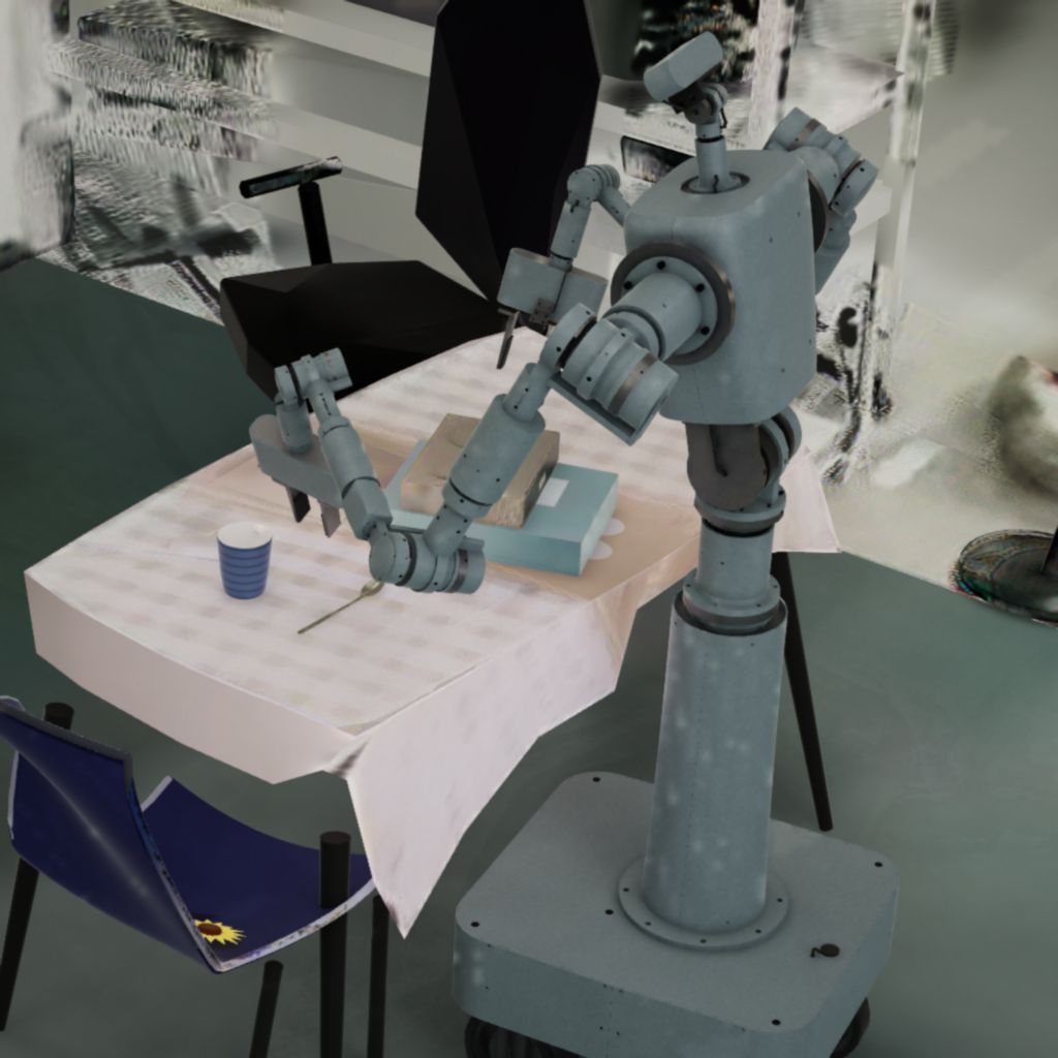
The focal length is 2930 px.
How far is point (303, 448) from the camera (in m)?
4.031
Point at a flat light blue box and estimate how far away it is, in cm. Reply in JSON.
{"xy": [589, 503], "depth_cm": 439.7}
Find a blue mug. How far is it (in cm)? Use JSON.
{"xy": [238, 571], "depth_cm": 417.9}
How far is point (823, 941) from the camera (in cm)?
426.6
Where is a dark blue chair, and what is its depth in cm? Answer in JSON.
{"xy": [157, 866], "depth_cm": 375.9}
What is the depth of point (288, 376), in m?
3.919
